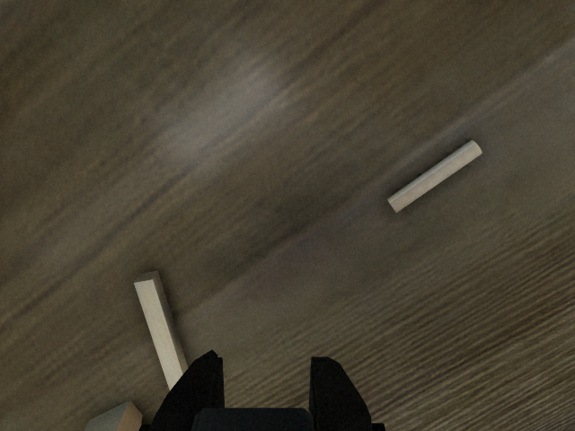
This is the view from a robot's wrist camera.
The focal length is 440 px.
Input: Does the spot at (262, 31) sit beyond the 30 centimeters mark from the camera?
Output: No
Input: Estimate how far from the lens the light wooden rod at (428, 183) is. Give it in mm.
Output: Roughly 210 millimeters.
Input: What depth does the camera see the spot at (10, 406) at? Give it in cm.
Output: Maybe 25.8 centimeters.
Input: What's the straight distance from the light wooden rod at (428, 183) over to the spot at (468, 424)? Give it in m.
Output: It comes to 0.160 meters.
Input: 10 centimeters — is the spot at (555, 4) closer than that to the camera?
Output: No
